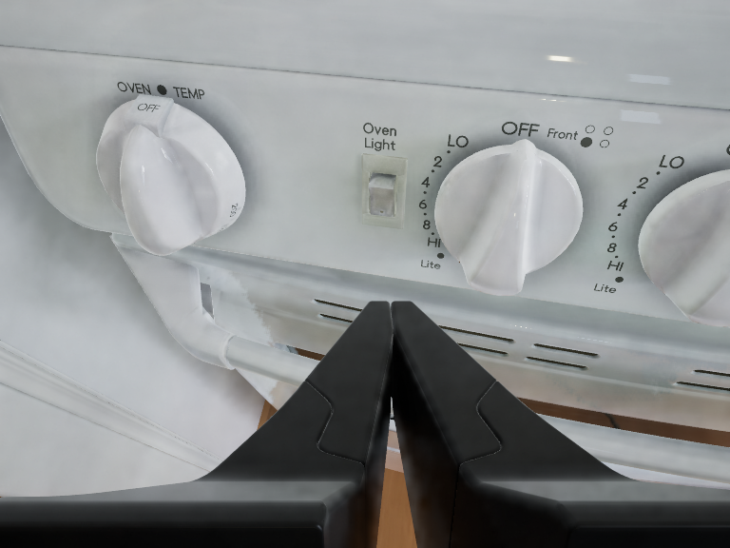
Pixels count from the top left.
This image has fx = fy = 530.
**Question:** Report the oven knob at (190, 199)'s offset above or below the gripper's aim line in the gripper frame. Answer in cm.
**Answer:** down: 1.1

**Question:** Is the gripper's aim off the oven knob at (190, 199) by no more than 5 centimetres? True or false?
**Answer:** False.

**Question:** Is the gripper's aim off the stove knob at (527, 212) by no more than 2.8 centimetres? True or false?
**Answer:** False.

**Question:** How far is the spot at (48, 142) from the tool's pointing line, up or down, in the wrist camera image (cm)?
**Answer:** up: 0.3

